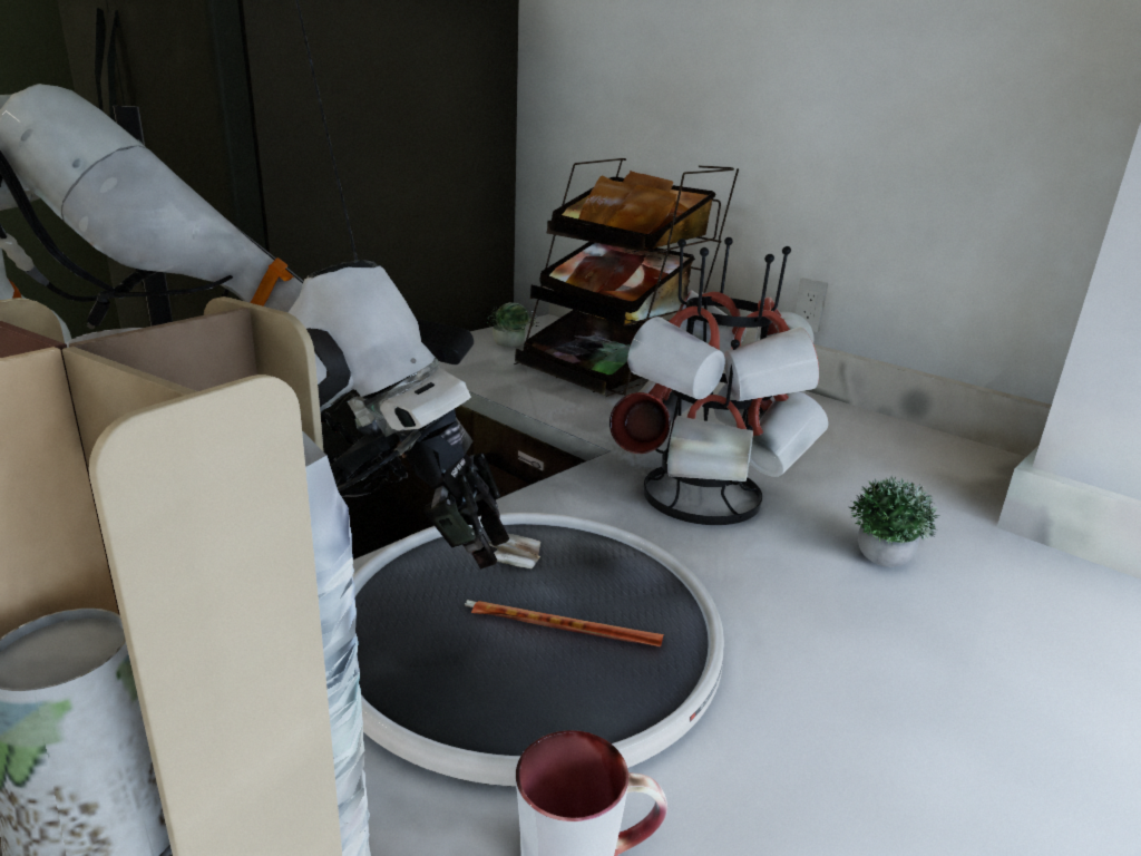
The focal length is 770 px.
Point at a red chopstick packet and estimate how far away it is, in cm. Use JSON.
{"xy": [476, 605], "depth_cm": 90.6}
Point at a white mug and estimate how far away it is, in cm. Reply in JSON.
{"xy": [576, 819], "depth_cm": 55.3}
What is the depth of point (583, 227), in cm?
168.2
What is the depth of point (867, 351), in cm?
165.1
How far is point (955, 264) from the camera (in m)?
1.485
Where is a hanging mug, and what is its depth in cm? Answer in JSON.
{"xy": [692, 373], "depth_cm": 102.7}
